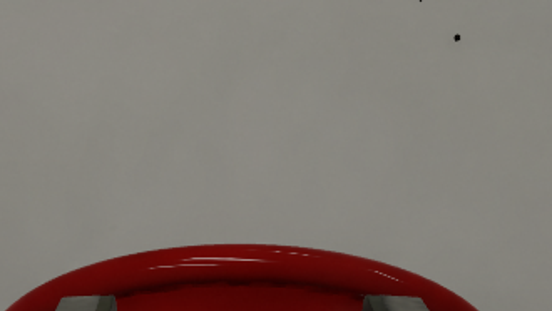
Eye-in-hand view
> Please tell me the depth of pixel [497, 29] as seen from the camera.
around 37.7cm
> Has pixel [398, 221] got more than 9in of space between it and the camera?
yes
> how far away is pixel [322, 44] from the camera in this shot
around 37.0cm
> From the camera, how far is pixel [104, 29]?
around 36.9cm
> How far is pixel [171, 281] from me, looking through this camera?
around 20.6cm
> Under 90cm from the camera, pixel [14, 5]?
yes
